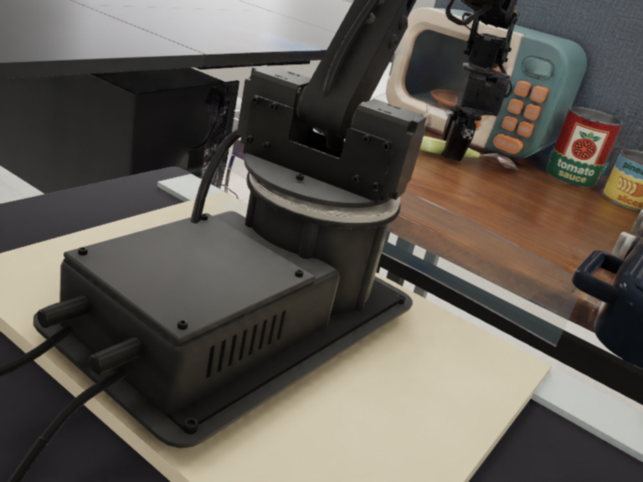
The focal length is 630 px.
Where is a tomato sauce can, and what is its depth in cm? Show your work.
Position in the image: (578, 156)
Opposite edges: (569, 183), (593, 121)
Size in the image = sqrt((593 - 569)^2 + (183 - 121)^2) = 66 px
True size: about 8.0 cm
Depth = focal length * true size / size in the image = 630 * 8.0 / 66 = 76.4 cm
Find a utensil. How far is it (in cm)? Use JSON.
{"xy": [475, 154], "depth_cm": 76.9}
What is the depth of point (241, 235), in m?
0.358
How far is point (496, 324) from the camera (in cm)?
94.7
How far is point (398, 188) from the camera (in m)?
0.355
